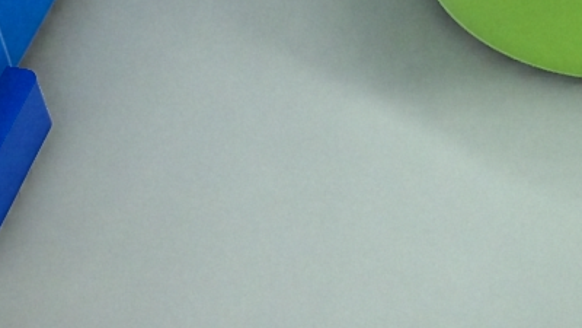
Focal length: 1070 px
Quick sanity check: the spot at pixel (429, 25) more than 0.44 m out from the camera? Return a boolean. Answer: False
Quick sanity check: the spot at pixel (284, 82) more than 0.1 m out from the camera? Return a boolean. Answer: True
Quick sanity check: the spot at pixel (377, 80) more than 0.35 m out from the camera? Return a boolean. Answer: False
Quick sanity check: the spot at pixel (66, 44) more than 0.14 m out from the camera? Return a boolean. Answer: True
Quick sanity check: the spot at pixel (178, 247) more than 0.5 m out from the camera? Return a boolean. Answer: False
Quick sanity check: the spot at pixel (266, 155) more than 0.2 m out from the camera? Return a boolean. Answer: True
